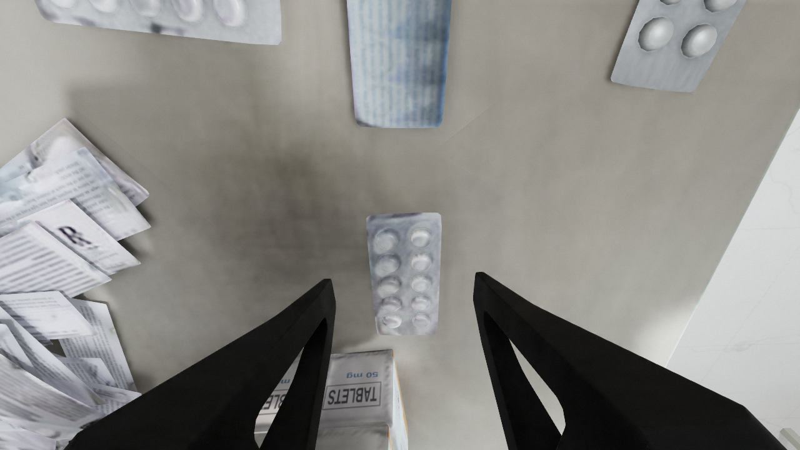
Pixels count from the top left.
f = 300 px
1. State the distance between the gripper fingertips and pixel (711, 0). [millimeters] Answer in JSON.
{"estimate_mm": 141}
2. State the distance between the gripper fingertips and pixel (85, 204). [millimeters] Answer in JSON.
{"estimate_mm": 138}
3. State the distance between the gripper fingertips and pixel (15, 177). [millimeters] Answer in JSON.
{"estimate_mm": 167}
